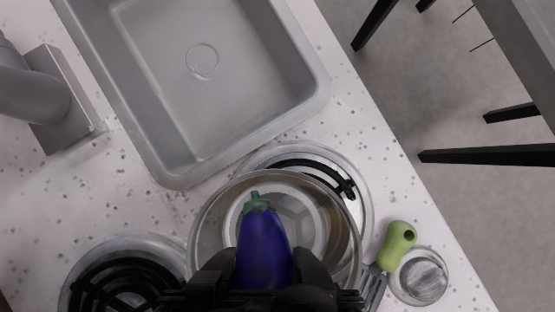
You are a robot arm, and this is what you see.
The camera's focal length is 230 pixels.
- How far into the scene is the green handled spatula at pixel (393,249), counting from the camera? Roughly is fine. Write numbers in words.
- nineteen centimetres
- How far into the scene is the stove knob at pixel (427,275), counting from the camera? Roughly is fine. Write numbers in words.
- nineteen centimetres
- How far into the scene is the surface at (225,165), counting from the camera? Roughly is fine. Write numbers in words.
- twenty-one centimetres
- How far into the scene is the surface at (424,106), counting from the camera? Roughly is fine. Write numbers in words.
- eighty-one centimetres
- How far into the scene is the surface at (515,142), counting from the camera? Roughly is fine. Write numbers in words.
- eighty-one centimetres
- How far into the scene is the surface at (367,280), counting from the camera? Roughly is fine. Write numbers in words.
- twenty centimetres
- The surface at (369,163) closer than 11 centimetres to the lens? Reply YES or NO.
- NO
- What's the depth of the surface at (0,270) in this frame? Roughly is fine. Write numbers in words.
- twenty-one centimetres
